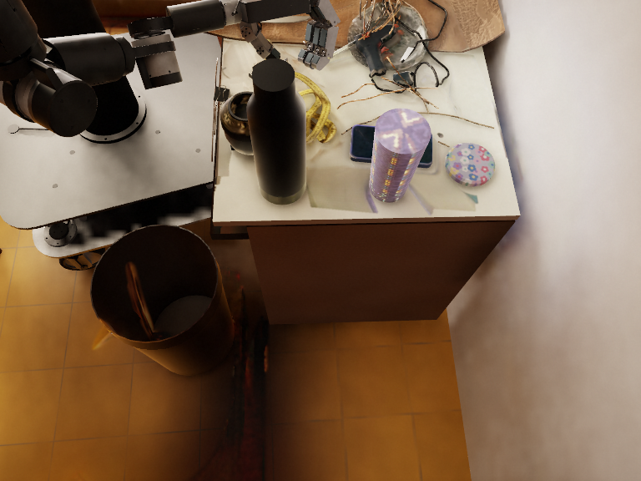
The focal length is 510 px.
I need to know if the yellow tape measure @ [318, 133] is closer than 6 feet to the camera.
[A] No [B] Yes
[B] Yes
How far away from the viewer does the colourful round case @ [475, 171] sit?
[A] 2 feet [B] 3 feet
[B] 3 feet
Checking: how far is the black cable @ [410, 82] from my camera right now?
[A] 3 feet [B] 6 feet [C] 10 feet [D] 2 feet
[A] 3 feet
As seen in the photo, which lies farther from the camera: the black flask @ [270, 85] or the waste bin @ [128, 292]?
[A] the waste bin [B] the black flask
[A] the waste bin
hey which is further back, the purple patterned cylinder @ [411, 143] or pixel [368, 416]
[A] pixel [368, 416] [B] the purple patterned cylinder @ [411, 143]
[A] pixel [368, 416]
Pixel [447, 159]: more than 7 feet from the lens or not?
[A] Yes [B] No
[B] No
